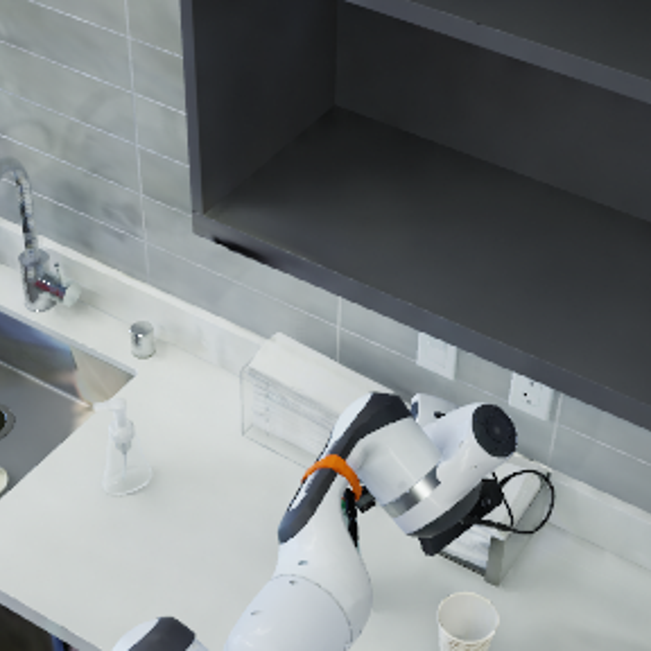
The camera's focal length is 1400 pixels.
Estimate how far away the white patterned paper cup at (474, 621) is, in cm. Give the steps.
True size ≈ 9.1 cm
Opposite edges: (436, 621), (499, 621)
Size in pixels = 499 − 436 = 63 px
Distance from the camera = focal length × true size ÷ size in pixels = 1400 × 9.1 ÷ 63 = 202.2 cm
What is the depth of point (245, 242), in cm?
180.0
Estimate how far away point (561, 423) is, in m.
2.161
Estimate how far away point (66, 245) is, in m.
2.604
